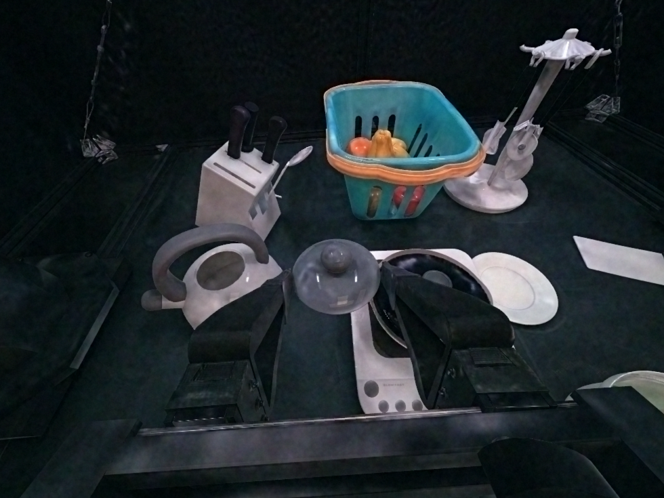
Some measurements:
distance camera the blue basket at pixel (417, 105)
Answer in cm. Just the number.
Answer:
39.8
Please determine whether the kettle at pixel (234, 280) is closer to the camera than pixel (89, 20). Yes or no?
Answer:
Yes.
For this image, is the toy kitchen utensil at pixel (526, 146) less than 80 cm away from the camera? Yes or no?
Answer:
Yes.
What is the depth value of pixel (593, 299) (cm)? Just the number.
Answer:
28.2
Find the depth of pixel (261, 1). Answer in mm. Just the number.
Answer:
367
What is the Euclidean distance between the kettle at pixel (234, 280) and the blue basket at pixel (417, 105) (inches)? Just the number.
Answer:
16.5
